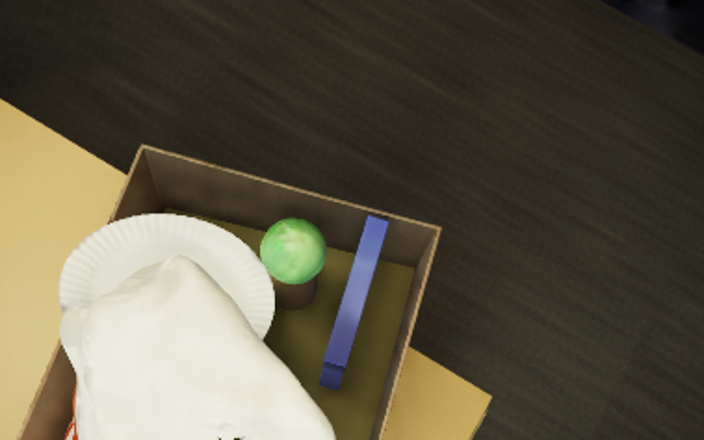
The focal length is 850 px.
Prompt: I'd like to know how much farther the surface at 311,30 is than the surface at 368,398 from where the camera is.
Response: About 1.20 m.

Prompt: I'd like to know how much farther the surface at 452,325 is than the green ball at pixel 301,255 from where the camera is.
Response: About 1.04 m.

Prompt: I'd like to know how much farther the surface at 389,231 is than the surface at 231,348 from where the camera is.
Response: About 0.23 m.

